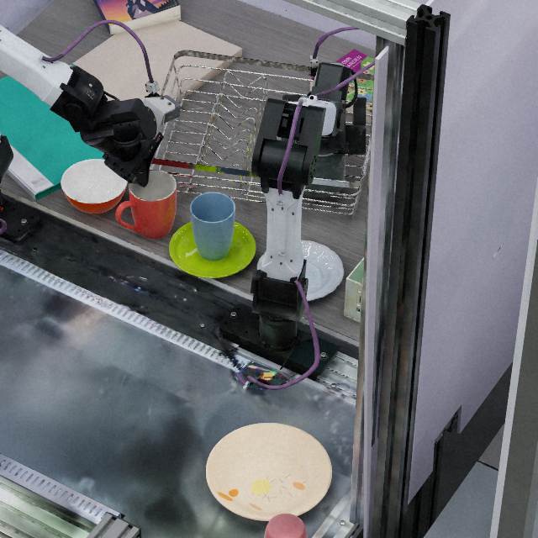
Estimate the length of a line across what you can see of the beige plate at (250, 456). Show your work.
True size ≈ 19.7 cm
Edge pixels: (206, 472), (332, 472)
Size in pixels = 332 − 206 = 126 px
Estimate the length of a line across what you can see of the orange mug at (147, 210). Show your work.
True size ≈ 11.9 cm
Edge pixels: (137, 232), (167, 172)
Size in pixels = √((167 − 137)² + (232 − 172)²) = 67 px
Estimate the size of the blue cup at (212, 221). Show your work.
True size ≈ 12.3 cm
Edge pixels: (212, 191), (212, 261)
Size in pixels = 261 − 191 = 70 px
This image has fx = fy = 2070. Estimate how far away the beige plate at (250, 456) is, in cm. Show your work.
Distance from the camera = focal length × true size ÷ size in pixels = 2070 × 19.7 ÷ 126 = 323.6 cm
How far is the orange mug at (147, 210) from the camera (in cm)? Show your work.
Distance from the camera = focal length × true size ÷ size in pixels = 2070 × 11.9 ÷ 67 = 367.7 cm
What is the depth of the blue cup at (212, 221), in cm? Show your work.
Distance from the camera = focal length × true size ÷ size in pixels = 2070 × 12.3 ÷ 70 = 363.7 cm
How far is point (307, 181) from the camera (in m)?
3.184
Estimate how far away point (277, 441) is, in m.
3.298
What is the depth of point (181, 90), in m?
3.914
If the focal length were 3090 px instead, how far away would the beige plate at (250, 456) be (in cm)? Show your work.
Distance from the camera = focal length × true size ÷ size in pixels = 3090 × 19.7 ÷ 126 = 483.1 cm
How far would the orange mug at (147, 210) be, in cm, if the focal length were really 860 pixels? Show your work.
Distance from the camera = focal length × true size ÷ size in pixels = 860 × 11.9 ÷ 67 = 152.7 cm
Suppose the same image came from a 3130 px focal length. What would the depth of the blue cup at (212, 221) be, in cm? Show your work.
Distance from the camera = focal length × true size ÷ size in pixels = 3130 × 12.3 ÷ 70 = 550.0 cm
